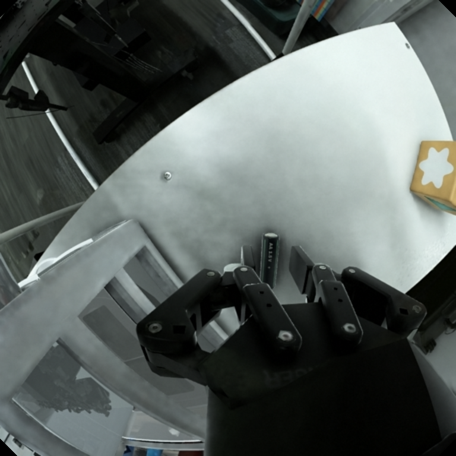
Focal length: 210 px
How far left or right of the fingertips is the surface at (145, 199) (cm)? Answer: 10.5 to the left
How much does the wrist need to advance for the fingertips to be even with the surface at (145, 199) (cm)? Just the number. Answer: 2.0
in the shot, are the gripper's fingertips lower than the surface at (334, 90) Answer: yes
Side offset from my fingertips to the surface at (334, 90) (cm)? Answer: 5.7 to the right
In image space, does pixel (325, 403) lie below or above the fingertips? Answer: below
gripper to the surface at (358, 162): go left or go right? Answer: right
